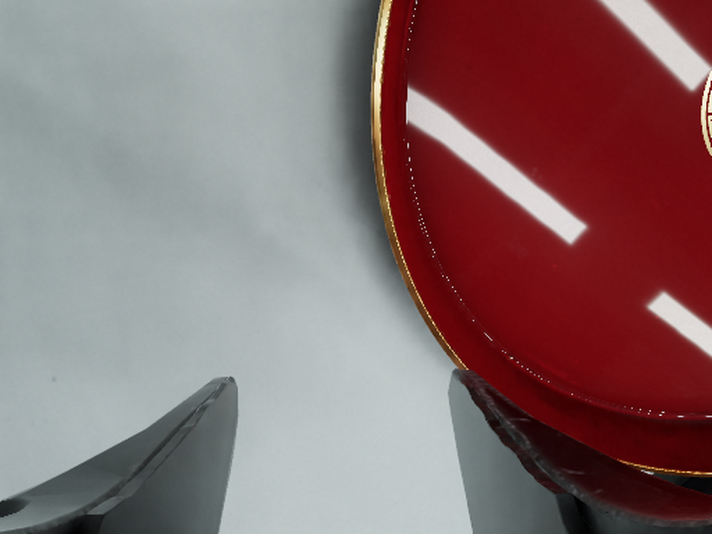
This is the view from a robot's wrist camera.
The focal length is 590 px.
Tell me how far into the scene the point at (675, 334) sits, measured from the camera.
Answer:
about 9.5 in
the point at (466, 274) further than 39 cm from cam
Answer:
nope
